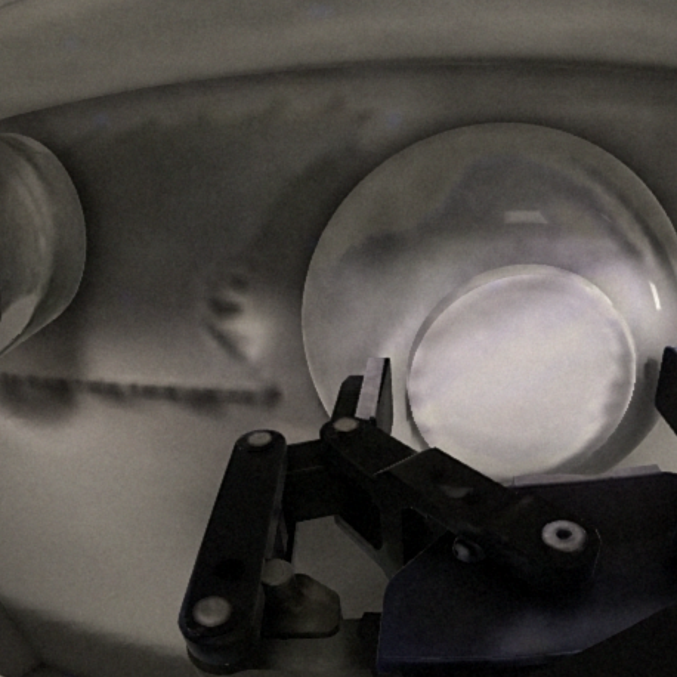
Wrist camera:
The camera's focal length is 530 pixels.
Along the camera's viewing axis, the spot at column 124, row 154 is 19 centimeters out.
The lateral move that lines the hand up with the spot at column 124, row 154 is 15 centimeters left.
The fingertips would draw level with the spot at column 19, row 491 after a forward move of 3 centimeters.
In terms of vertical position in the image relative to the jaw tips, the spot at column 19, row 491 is further down.
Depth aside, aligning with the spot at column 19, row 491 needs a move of 27 centimeters left and 12 centimeters down.
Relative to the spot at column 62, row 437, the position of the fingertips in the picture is higher.
